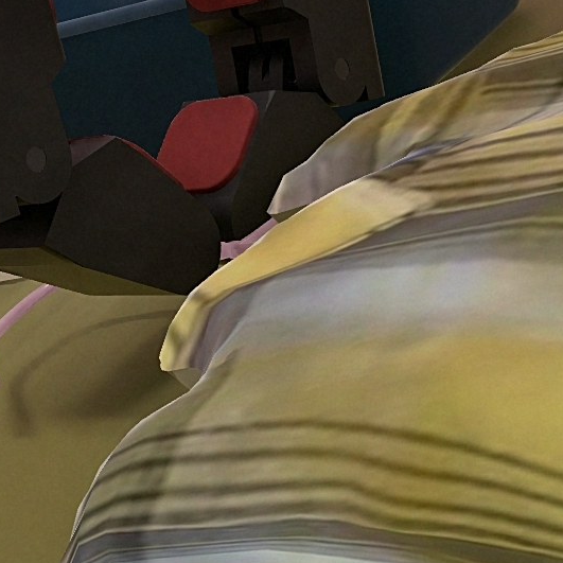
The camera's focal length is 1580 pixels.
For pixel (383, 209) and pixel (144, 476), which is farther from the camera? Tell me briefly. Pixel (383, 209), by depth.
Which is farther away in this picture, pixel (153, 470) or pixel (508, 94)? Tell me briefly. Pixel (508, 94) sits farther back.
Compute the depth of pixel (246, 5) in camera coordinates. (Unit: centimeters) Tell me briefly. I'd estimate 44.5 centimeters.
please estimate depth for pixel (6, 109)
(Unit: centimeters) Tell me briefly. Maybe 36.8 centimeters.
